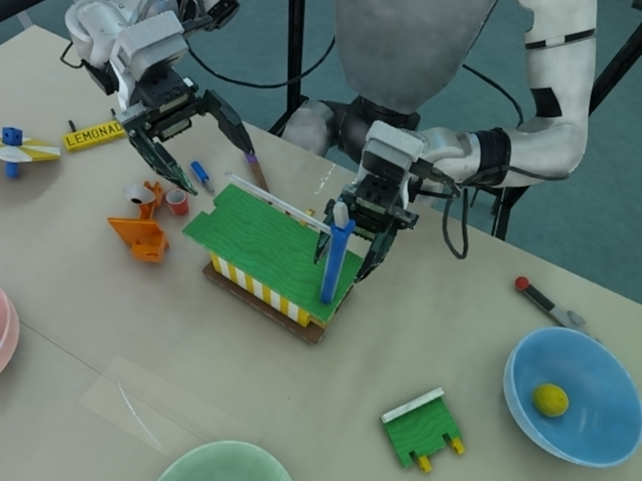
Taking depth into account, the lemon @ (542, 396) and pixel (31, 375) are 53.5 centimeters apart.
The camera sees the juicer @ (149, 238) at a depth of 47.0 centimeters.
The distance from the blue bowl @ (597, 379) to pixel (569, 361) is 3.0 centimeters.
The photo places the blue bowl @ (597, 379) at a depth of 42.6 centimeters.
The estimated distance from the juicer @ (149, 238) to the pole @ (338, 251) is 28.4 centimeters.
